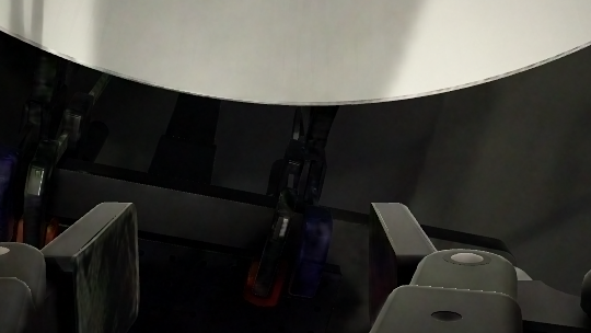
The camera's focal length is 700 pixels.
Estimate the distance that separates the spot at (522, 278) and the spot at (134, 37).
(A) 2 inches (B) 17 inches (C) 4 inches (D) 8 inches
(B)
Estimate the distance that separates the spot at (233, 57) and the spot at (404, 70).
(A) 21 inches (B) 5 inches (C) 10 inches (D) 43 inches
(B)
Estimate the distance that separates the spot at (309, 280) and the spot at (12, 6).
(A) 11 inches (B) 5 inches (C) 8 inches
(A)
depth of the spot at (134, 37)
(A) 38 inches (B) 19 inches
(B)
